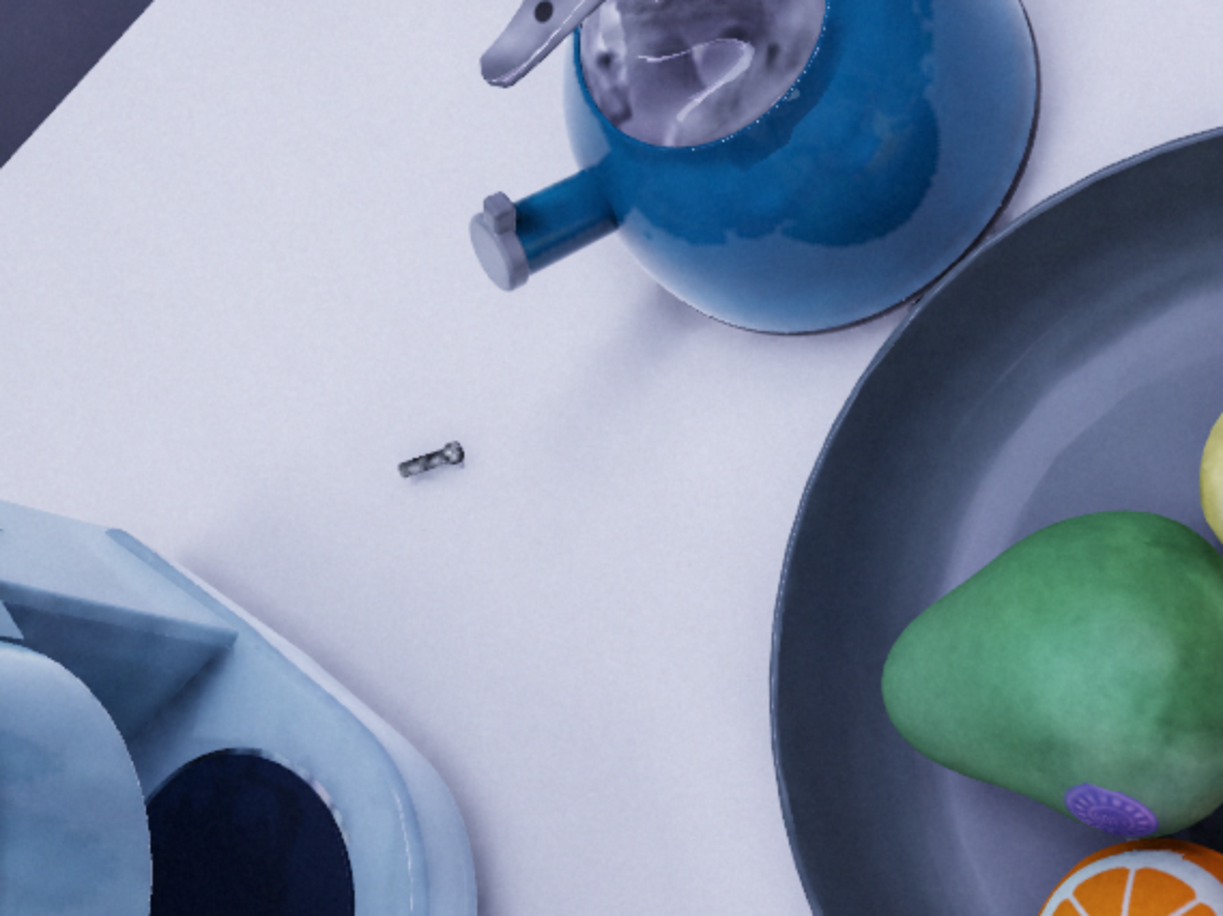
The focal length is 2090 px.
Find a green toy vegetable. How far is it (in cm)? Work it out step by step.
Pixel: (1131, 624)
Edge pixels: (1031, 798), (1150, 513)
Apparent size = sqrt((1150 - 1031)^2 + (798 - 513)^2) = 309 px
Physical size ≈ 6.7 cm
Depth = focal length * physical size / apparent size = 2090 * 6.7 / 309 = 45.3 cm
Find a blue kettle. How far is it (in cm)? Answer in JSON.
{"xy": [804, 250], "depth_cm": 51.6}
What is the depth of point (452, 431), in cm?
61.2
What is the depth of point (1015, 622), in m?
0.439
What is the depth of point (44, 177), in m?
0.737
